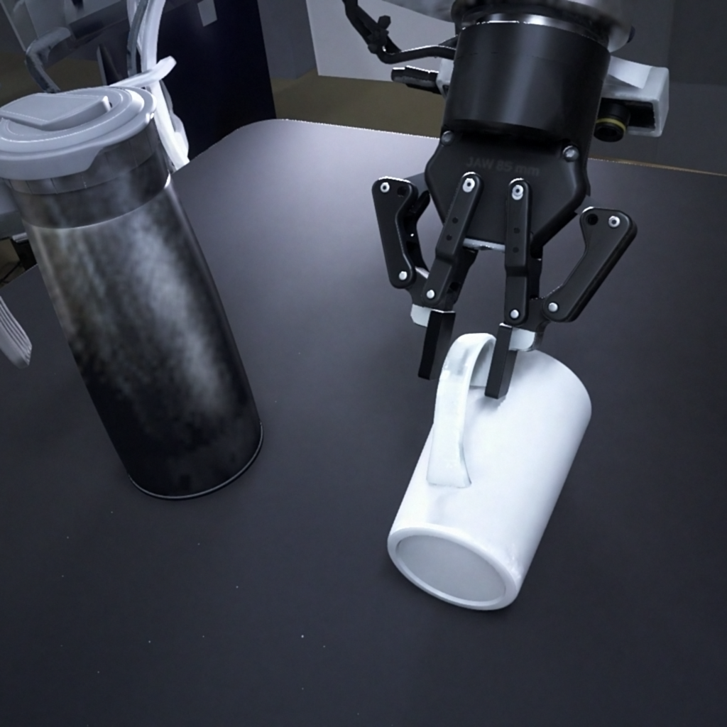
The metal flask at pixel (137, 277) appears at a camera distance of 0.389 m.
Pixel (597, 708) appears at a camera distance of 0.353 m.
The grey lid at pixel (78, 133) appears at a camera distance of 0.347 m.
